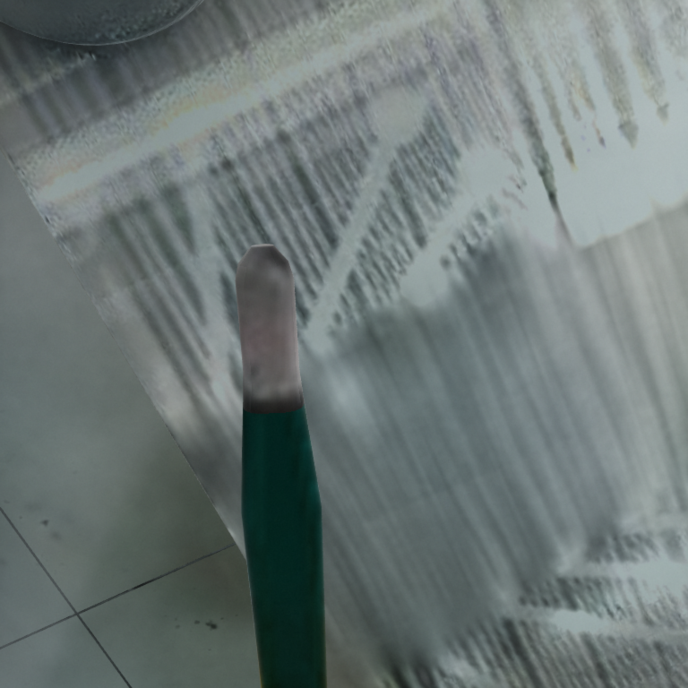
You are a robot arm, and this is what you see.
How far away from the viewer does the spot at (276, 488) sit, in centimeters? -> I'd say 7.4 centimeters.
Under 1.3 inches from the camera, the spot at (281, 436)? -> no
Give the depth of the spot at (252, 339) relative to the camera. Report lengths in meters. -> The camera is 0.069 meters from the spot at (252, 339).
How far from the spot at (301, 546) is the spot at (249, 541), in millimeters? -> They're about 5 millimeters apart.
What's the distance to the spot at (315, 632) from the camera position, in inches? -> Maybe 3.2 inches.
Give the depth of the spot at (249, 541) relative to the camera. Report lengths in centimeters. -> Its depth is about 7.6 centimeters.
